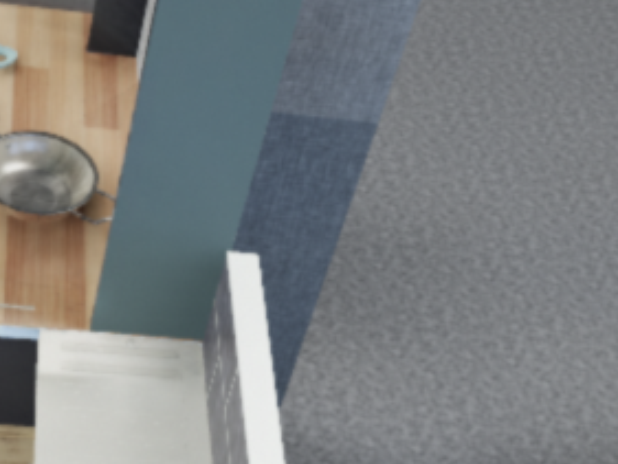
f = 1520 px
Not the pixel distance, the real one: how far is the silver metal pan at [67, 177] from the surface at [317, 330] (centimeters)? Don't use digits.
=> eighty-five centimetres
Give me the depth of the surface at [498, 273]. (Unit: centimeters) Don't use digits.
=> two hundred nineteen centimetres
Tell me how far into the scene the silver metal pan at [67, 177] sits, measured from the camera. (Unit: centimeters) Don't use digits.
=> one hundred twenty-one centimetres
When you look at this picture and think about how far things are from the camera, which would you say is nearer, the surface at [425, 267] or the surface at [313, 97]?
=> the surface at [313, 97]
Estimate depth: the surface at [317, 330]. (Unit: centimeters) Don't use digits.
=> two hundred two centimetres
